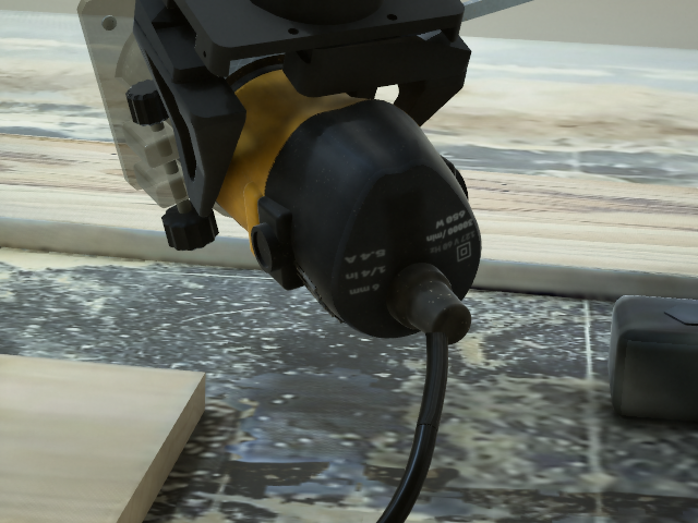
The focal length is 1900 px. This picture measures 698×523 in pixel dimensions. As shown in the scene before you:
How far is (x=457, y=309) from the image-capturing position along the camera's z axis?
65.9 centimetres

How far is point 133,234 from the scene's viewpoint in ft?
3.224

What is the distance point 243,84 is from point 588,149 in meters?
0.572

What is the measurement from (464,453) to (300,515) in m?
0.091

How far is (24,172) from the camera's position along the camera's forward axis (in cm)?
108.1

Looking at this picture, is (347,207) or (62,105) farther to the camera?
(62,105)

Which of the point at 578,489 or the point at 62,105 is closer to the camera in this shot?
the point at 578,489

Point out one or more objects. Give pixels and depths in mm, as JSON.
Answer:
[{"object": "black power cord", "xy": [420, 465], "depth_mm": 617}]

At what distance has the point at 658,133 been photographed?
1.340 meters

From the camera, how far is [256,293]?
94.2cm

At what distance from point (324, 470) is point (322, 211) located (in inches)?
4.50

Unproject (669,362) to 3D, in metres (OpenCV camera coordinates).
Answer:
(0.132, 0.041, 0.781)

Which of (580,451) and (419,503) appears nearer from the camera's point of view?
(419,503)

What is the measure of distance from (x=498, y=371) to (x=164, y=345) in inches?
5.97

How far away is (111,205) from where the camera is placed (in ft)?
3.352

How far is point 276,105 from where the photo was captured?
2.371 ft

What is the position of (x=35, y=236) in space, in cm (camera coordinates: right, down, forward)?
(-16.4, -1.3, 99.2)

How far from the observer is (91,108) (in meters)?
1.338
